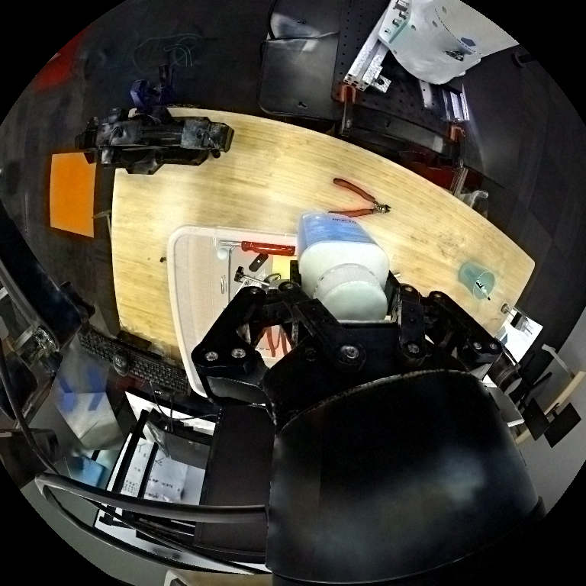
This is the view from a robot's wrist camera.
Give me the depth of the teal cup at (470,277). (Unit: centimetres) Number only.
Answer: 43.1
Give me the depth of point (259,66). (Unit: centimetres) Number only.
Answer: 78.4
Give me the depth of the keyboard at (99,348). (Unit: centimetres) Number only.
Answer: 54.5
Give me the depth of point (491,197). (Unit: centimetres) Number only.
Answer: 106.0
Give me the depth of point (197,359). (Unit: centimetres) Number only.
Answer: 7.6
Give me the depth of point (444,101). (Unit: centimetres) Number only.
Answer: 28.9
